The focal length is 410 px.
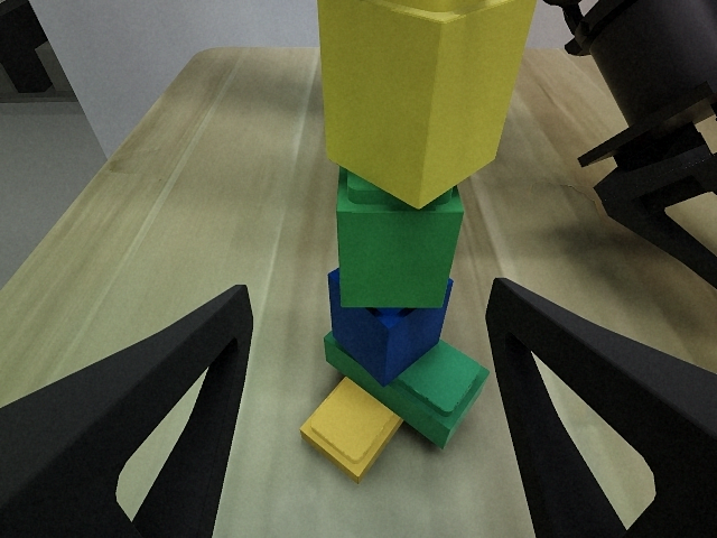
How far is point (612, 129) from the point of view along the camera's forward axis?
38.2 cm

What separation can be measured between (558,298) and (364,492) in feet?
0.50

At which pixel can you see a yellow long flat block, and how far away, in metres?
(348, 428), 0.168 metres

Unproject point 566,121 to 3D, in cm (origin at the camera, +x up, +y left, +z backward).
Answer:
(14.2, -20.1, -39.3)

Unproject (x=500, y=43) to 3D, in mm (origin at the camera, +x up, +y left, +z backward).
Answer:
(45, -28, -80)

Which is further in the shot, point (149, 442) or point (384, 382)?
point (149, 442)

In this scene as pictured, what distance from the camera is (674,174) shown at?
7.07 inches

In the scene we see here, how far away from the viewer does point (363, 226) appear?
104 millimetres

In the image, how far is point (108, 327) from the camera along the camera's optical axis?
22.2 centimetres

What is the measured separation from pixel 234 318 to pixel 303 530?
105mm

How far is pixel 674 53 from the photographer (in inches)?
7.43

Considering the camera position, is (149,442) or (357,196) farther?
(149,442)

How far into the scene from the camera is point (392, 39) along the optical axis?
7.4 centimetres

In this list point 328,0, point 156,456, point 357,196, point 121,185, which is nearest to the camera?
point 328,0

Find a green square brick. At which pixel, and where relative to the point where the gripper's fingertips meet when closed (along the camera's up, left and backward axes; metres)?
[418, 258], offset (0.011, -0.014, -0.001)

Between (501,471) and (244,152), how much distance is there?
30.4cm

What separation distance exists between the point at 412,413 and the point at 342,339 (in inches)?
1.58

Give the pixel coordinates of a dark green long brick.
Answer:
(440, 393)

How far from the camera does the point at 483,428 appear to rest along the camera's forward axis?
18.3 centimetres

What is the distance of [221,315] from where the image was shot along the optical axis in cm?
8.9
